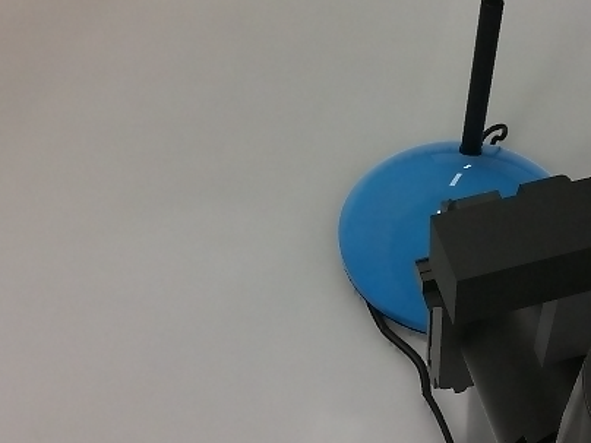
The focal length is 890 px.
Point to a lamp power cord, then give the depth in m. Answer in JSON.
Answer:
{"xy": [398, 341], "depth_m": 0.472}

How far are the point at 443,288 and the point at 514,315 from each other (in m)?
0.064

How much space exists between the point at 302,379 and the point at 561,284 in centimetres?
22.6

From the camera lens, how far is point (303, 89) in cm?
62.4

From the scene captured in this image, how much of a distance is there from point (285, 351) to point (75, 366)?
114mm

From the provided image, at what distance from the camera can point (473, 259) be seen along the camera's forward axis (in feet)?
0.842

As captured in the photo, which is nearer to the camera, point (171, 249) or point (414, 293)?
point (414, 293)

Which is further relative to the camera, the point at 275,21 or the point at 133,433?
the point at 275,21

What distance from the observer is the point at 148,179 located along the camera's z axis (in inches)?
22.95

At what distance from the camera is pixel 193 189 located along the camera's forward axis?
57.2cm

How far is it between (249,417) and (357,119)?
0.746 feet

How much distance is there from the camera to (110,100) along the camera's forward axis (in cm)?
64.0

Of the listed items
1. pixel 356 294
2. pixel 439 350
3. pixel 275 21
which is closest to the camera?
pixel 439 350

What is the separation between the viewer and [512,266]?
254 millimetres

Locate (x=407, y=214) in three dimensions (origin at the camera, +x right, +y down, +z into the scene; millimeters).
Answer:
(62, -4, 486)

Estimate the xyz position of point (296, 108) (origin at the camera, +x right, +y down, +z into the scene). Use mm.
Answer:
(1, -78, 611)

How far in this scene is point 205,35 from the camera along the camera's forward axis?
2.226 ft

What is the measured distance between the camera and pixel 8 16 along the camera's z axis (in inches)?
28.49
